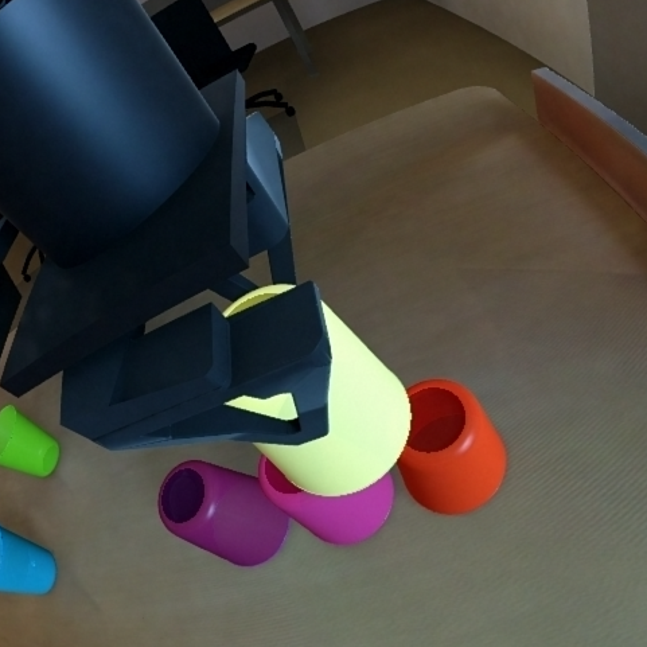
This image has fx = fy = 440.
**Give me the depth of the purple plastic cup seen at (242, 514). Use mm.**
Depth: 277 mm.

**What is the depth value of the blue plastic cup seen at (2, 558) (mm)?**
The blue plastic cup seen at (2, 558) sits about 313 mm away.

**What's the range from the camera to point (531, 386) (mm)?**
Close to 299 mm.

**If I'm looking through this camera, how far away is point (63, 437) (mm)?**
499 mm.

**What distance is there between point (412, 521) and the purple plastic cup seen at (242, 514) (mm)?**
Straight line: 118 mm.

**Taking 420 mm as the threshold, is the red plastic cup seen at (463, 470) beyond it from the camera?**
no

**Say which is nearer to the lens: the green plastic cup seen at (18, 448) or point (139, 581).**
Point (139, 581) sits closer.

